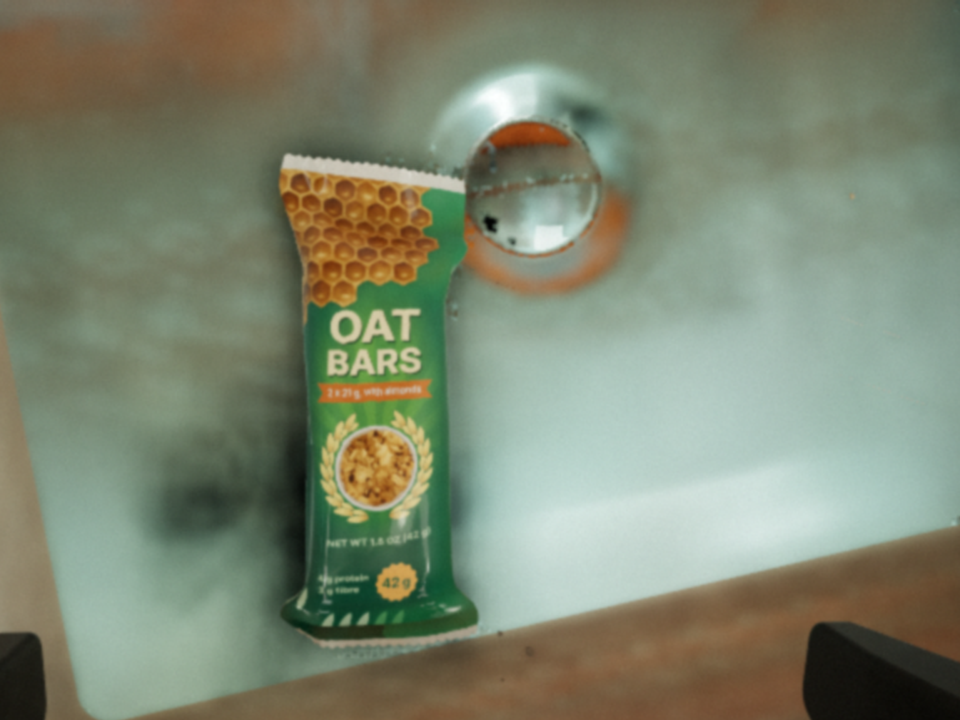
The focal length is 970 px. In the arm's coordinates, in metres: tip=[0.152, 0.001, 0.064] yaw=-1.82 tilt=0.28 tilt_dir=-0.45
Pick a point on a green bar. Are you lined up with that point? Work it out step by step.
Green bar: pixel (369, 547)
Where the gripper would land: (357, 523)
Error right in the picture ≈ 0.004 m
Error up in the picture ≈ -0.006 m
Picture right, in the arm's axes = (cos(yaw), sin(yaw)) = (cos(-1.82), sin(-1.82)) = (-0.247, -0.969)
Picture up, in the arm's axes = (-sin(yaw), cos(yaw)) = (0.969, -0.247)
Move = error right × picture right + error up × picture up = 0.004 × (-0.247, -0.969) + (-0.006) × (0.969, -0.247) = (-0.007, -0.002) m
Target = tip + move = (0.152, 0.001) + (-0.007, -0.002) = (0.145, -0.001) m
Distance to move = √((-0.007)² + (-0.002)²) = 0.007 m
Lined up (within 0.02 m)? 0.007 < 0.02, so yes
